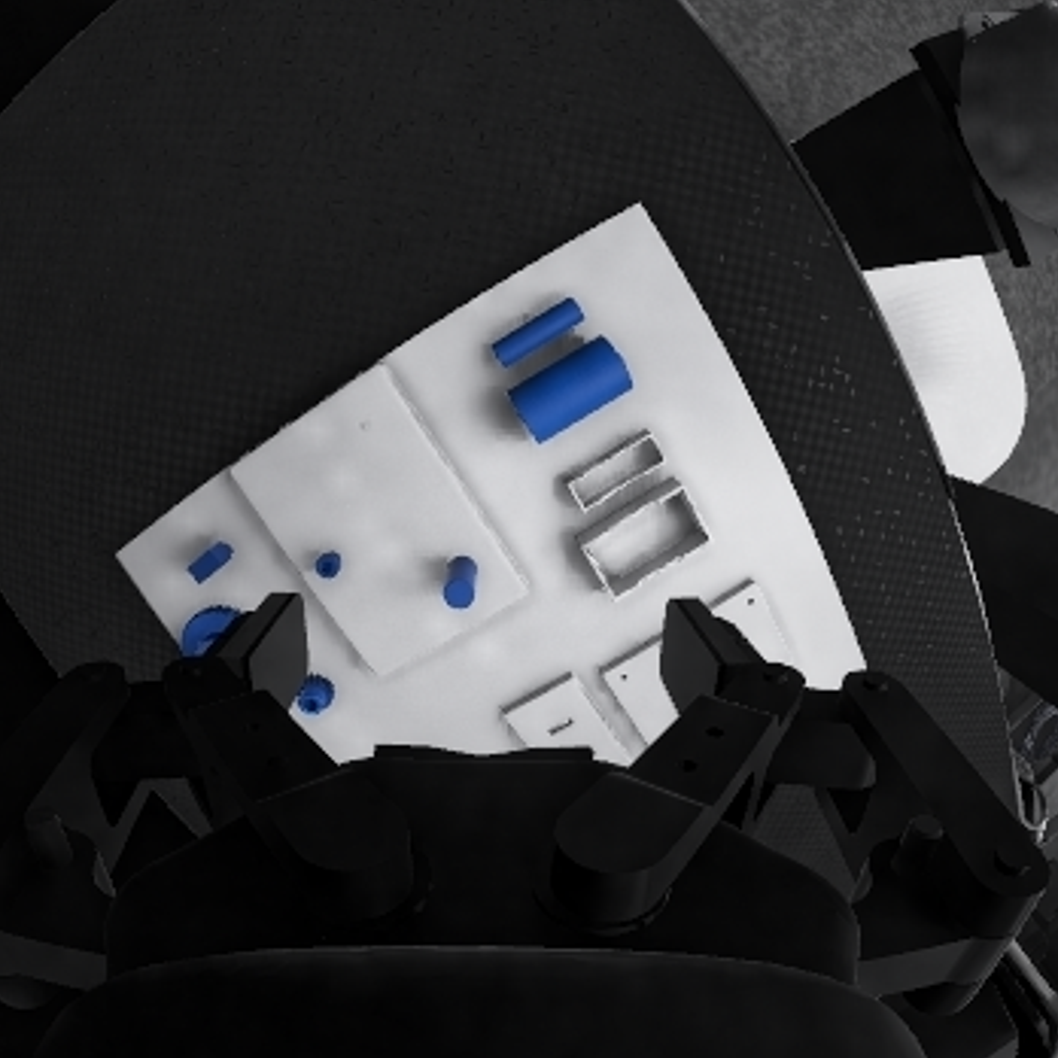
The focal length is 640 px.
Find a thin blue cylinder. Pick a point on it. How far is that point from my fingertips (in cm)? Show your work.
Where the fingertips would meet: pixel (484, 625), depth ≈ 15.3 cm
Thin blue cylinder: pixel (560, 311), depth ≈ 32.2 cm
Ahead = object depth - fingertip depth = 32.2 - 15.3 = 16.9 cm
Right of the fingertips ≈ 3.5 cm
Down from the fingertips ≈ -12.6 cm
Total distance = √(ahead² + right² + down²) = √(16.9² + 3.5² + (-12.6)²) = 21.4 cm
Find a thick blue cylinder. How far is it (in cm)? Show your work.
Position in the image: (560, 384)
Edges: (520, 419), (622, 358)
Apparent span = √((622 - 520)² + (419 - 358)²) = 119 px
Actual span ≈ 6.0 cm
Depth = focal length × actual span / apparent span = 640 × 6.0 / 119 = 32.3 cm
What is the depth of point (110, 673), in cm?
9.5
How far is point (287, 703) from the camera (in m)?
0.129
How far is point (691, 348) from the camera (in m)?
0.342
